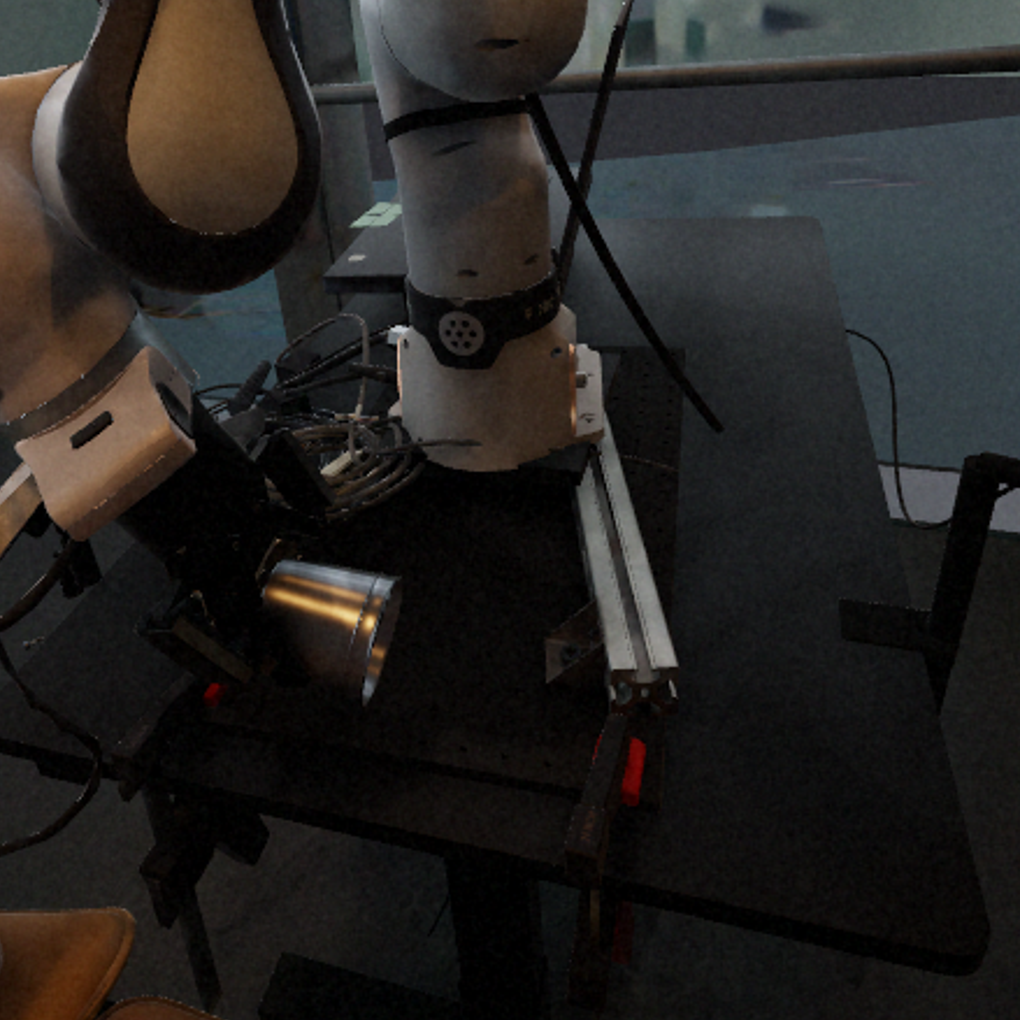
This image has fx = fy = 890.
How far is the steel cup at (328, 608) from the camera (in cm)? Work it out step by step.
Actual span ≈ 6.4 cm
Opposite edges: (311, 679), (339, 567)
Span in the image = √((339 − 311)² + (679 − 567)²) = 115 px
Depth = focal length × actual span / span in the image = 890 × 6.4 / 115 = 49.5 cm
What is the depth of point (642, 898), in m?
0.46
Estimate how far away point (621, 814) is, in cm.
48.8
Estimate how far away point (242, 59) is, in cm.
31.7
